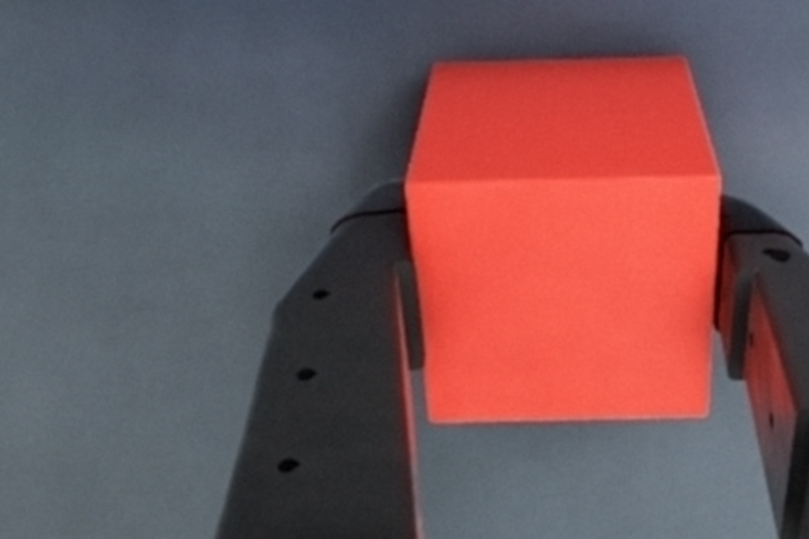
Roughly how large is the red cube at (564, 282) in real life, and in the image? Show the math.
Physical size ≈ 4.0 cm
Opposite edges: (559, 60), (568, 418)
Apparent size = √((568 - 559)² + (418 - 60)²) = 358 px
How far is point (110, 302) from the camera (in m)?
0.144
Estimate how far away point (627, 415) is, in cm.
11.4
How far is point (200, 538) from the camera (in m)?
0.164
